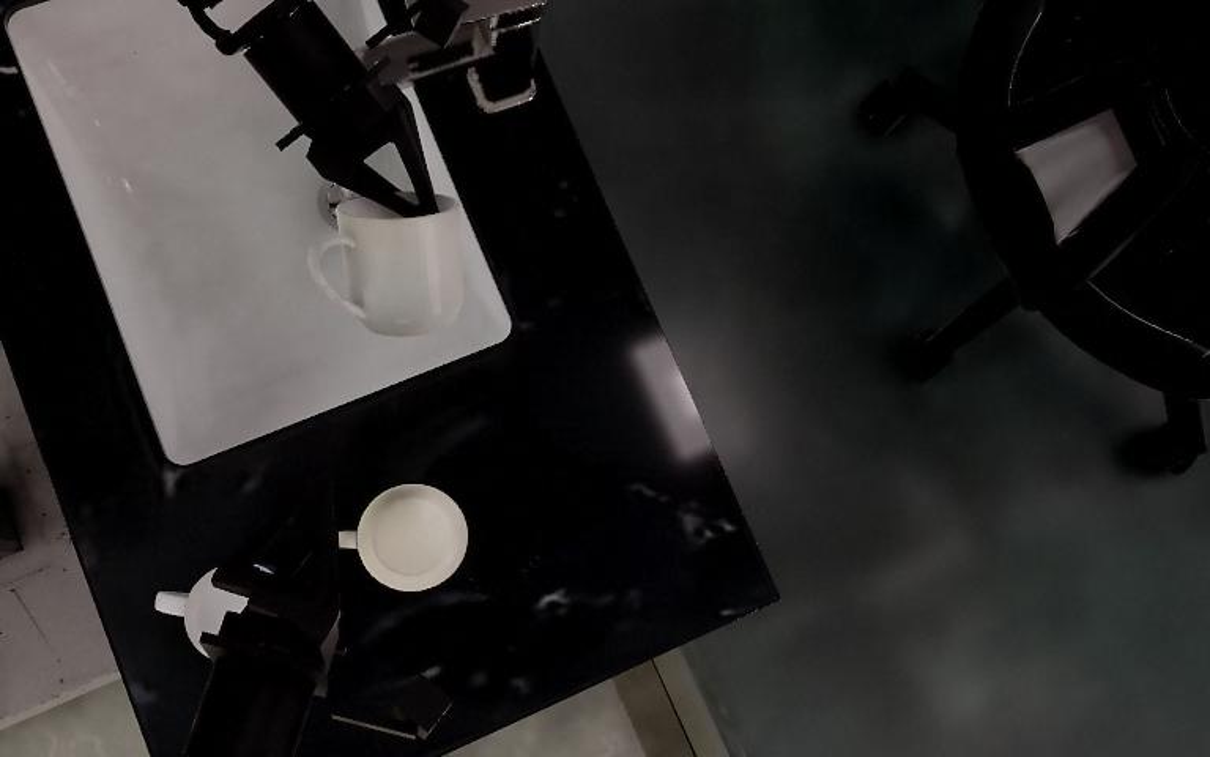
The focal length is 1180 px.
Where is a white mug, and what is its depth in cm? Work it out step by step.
Position in the image: (402, 549)
Endpoints: (372, 575), (450, 497)
Apparent size = √((450 - 372)² + (575 - 497)²) = 110 px
Actual size ≈ 7.9 cm
Distance from the camera = focal length × actual size / apparent size = 1180 × 7.9 / 110 = 84.7 cm
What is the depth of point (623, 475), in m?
0.989
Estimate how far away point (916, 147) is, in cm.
166.5
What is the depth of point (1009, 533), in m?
1.580
